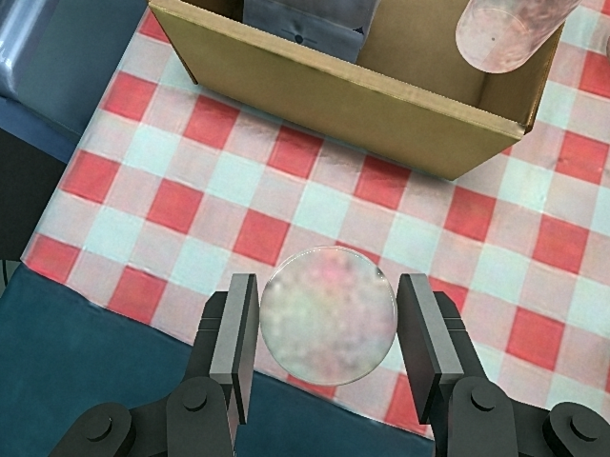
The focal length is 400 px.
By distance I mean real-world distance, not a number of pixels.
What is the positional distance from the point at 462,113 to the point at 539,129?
15.4cm

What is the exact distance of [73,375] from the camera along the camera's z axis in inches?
12.68

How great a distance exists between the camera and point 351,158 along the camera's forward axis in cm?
34.9

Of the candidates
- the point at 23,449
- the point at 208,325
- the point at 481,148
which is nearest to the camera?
the point at 208,325

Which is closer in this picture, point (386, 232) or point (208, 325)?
point (208, 325)

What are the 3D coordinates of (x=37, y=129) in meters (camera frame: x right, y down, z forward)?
(-0.389, -0.143, 0.577)

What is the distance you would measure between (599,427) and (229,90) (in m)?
0.337

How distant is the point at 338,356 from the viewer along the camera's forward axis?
0.120 m

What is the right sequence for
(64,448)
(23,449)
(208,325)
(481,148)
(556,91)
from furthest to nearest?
(556,91), (23,449), (481,148), (208,325), (64,448)

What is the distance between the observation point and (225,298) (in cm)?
11.6

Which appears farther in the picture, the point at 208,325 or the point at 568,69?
the point at 568,69

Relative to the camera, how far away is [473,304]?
0.326 metres

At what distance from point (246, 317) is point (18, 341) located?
1.054ft

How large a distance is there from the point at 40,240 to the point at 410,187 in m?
0.322

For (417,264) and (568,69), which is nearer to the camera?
(417,264)

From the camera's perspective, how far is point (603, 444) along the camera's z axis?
3.03 inches

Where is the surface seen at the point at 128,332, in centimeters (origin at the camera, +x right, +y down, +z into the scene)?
(-14.6, 8.6, 32.7)

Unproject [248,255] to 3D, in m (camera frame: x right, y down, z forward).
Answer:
(-0.048, 0.023, 0.336)

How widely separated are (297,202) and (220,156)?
0.080 m

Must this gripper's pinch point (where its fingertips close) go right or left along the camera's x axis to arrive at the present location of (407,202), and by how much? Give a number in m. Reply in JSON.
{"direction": "right", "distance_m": 0.081}

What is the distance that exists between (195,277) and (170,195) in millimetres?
76

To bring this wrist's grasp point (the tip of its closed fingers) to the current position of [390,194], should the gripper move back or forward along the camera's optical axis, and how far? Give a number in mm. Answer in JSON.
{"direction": "forward", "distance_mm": 219}

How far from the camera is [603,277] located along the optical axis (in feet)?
1.074

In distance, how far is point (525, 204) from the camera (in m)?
0.339

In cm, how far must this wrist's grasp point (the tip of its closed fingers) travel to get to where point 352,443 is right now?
23.7

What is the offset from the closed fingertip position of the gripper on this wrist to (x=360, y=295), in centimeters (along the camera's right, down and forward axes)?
(1.0, -0.3, -0.1)

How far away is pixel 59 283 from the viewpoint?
0.335m
